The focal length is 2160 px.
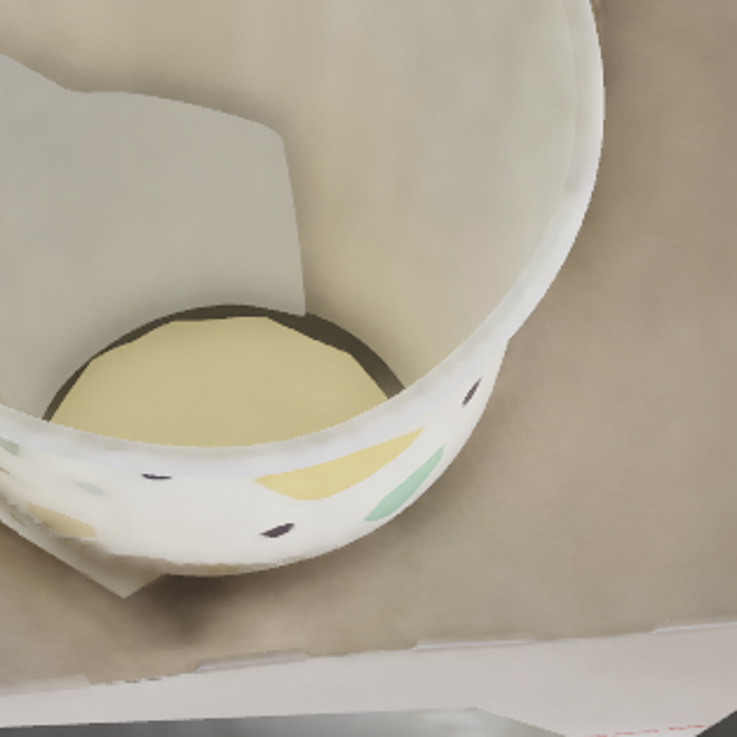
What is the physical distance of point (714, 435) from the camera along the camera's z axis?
253 mm

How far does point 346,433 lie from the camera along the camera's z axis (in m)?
0.204

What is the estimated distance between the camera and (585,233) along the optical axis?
262mm

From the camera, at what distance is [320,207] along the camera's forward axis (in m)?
0.307

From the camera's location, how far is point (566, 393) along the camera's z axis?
25.4 cm

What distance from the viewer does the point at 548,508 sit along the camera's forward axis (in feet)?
0.818

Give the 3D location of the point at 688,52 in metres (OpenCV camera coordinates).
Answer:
(0.040, -0.039, 0.269)

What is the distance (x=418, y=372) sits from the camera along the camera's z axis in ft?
1.035

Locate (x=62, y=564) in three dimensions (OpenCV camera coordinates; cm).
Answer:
(-3.5, 2.2, 24.5)

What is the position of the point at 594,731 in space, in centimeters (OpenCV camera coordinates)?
(2.9, 4.7, 29.1)

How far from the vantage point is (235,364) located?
0.319m

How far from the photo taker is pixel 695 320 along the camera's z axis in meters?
0.257
